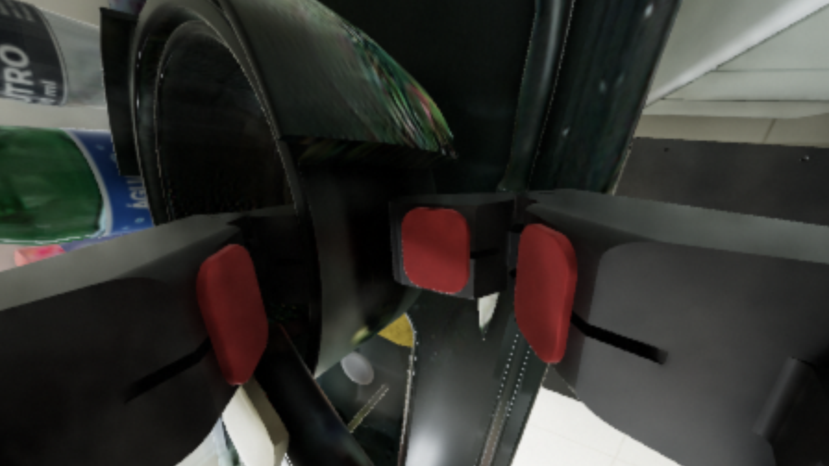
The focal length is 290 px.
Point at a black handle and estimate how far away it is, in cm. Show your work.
Pixel: (541, 97)
Edge pixels: (522, 77), (556, 84)
Span in the image = √((556 - 522)² + (84 - 77)²) = 35 px
Real span ≈ 2.1 cm
Distance = focal length × real span / span in the image = 290 × 2.1 / 35 = 17.4 cm
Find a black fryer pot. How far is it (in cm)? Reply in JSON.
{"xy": [343, 132], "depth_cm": 9.1}
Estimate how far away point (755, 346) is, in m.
0.04
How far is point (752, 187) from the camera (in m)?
0.56
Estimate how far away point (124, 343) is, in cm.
5.0
